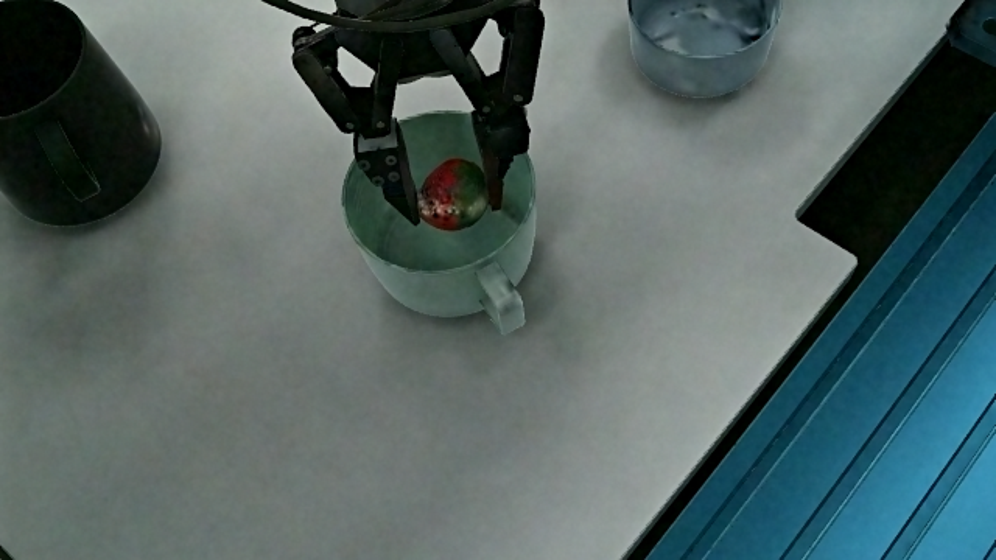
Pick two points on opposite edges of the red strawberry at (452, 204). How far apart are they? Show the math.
Actual span: about 4.4 cm
Endpoints: (452, 158), (452, 231)
Apparent span = 231 - 158 = 73 px
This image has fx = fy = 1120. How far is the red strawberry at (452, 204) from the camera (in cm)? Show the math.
Depth = focal length * actual span / apparent span = 1120 * 4.4 / 73 = 67.5 cm
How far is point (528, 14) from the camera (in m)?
0.599
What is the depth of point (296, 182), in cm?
82.9
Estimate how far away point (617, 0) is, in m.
0.884
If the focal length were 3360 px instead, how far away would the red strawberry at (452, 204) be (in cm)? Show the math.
Depth = focal length * actual span / apparent span = 3360 * 4.4 / 73 = 202.5 cm
